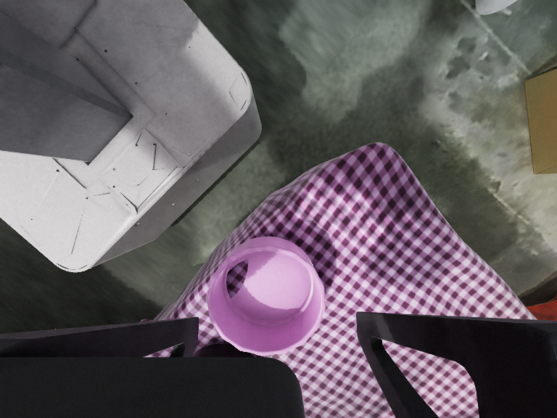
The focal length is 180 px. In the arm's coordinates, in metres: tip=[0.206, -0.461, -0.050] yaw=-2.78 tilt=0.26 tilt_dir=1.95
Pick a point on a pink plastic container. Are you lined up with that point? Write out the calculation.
Pink plastic container: pixel (295, 292)
Going straight down, the gripper lands at: (277, 297)
Error right in the image ≈ 0.013 m
Error up in the image ≈ 0.005 m
Image right, in the arm's axes = (cos(yaw), sin(yaw)) = (cos(-2.78), sin(-2.78)) = (-0.935, -0.354)
Image up, in the arm's axes = (-sin(yaw), cos(yaw)) = (0.354, -0.935)
Move = error right × image right + error up × image up = 0.013 × (-0.935, -0.354) + 0.005 × (0.354, -0.935) = (-0.010, -0.009) m
Target = tip + move = (0.206, -0.461) + (-0.010, -0.009) = (0.196, -0.470) m
Distance to move = √((-0.010)² + (-0.009)²) = 0.013 m
Lined up (within 0.02 m)? 0.013 < 0.02, so yes
